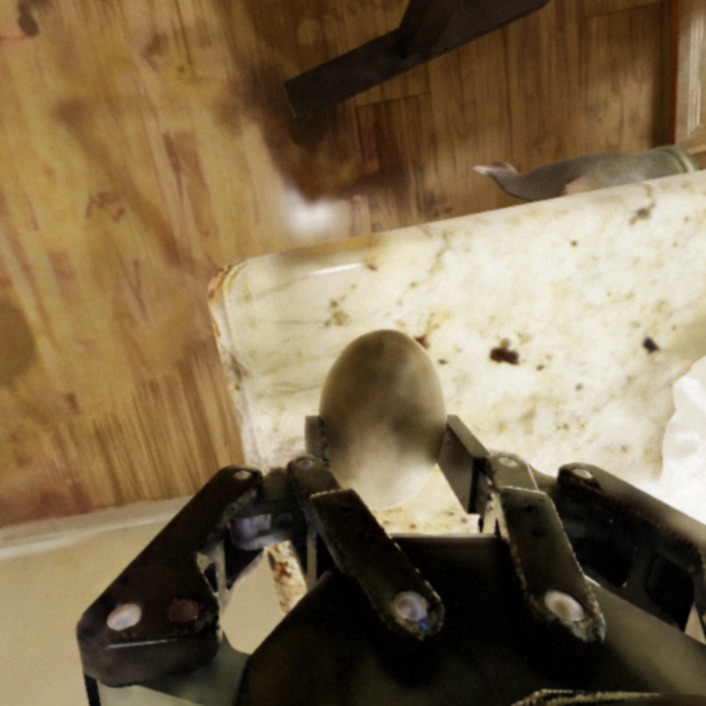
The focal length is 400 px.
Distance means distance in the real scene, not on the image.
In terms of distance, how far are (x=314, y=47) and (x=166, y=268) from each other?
0.657 m

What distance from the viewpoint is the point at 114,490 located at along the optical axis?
1.162 metres

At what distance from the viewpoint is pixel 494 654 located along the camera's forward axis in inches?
2.66

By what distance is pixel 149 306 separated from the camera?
1.053 meters

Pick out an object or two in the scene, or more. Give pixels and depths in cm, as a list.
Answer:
- brown potato (388,428): 13.8 cm

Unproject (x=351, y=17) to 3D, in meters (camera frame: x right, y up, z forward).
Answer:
(-0.016, 0.800, 0.965)

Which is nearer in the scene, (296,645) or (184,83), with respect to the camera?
(296,645)

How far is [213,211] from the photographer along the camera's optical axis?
3.346 ft

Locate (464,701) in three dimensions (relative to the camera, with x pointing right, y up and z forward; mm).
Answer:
(15, -50, 60)

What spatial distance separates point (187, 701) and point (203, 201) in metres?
1.117

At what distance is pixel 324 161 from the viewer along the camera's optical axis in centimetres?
102.9

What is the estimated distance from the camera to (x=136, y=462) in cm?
115.0

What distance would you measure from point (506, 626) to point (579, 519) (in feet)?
0.203

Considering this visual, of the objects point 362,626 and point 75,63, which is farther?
point 75,63

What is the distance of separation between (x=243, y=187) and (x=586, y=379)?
3.263 feet

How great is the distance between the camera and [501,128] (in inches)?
42.02

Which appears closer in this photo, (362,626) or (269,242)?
(362,626)

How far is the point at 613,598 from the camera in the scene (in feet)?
0.269
